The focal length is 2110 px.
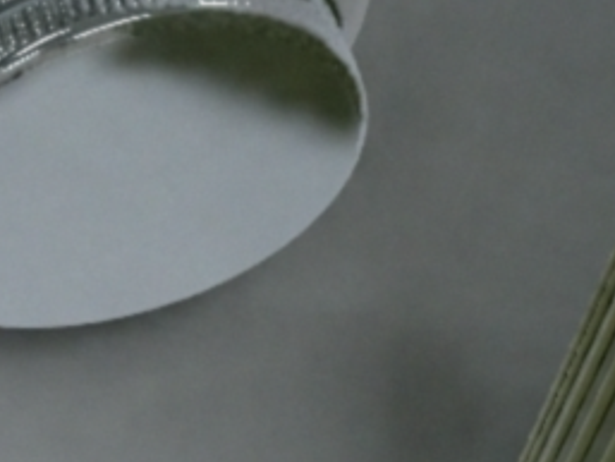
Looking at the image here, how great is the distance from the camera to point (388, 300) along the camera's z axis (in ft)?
0.858

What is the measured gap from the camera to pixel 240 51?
0.661 feet

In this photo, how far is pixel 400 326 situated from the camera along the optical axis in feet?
0.851

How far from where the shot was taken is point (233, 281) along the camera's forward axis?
25.8cm

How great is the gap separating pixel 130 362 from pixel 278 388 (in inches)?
0.70

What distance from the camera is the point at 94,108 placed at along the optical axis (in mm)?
201

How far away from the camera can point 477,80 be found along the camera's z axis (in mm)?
286

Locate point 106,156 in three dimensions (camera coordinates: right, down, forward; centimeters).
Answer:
(-2.0, -0.7, 20.8)

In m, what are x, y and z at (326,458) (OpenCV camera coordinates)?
(0.002, 0.027, 0.246)

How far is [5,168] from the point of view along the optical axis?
20.4 centimetres

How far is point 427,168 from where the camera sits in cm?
27.5

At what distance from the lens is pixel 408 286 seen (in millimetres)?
263

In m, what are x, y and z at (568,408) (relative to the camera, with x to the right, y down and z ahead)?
(0.021, 0.014, 0.167)

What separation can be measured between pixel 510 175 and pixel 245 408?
53mm
